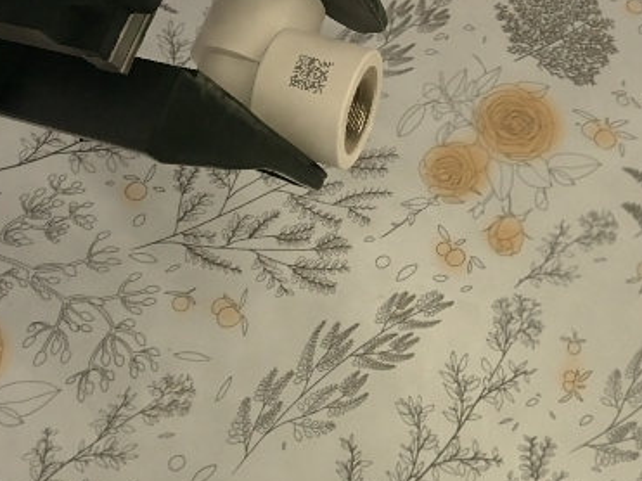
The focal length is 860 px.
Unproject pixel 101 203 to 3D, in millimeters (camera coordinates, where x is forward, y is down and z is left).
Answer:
(380, -16, 94)

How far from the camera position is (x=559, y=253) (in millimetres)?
382

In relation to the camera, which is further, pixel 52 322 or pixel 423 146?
pixel 423 146

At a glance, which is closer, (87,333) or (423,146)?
(87,333)

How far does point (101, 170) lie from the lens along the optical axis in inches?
15.19

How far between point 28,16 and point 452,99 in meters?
0.250

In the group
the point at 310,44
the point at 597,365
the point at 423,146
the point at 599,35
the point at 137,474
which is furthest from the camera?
the point at 599,35

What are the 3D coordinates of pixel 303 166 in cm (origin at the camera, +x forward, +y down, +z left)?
(25.4, -2.2, 0.5)

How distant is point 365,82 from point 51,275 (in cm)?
17.4

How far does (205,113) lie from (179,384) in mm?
171

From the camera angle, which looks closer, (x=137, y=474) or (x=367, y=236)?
(x=137, y=474)

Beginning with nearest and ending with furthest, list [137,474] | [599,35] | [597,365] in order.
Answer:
[137,474], [597,365], [599,35]

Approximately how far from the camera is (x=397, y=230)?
38.2cm

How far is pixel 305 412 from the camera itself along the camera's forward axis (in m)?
0.353

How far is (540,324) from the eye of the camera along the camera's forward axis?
0.370 m

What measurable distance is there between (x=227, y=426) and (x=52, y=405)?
68mm

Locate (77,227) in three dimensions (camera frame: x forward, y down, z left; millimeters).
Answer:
(376, -6, 102)

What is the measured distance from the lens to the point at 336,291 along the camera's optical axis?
371 mm

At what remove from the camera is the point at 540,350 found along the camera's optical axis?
1.200ft

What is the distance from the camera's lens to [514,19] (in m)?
0.424

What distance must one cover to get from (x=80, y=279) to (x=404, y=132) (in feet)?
0.511

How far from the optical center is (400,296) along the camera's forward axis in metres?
0.372

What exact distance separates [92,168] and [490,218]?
17.7cm
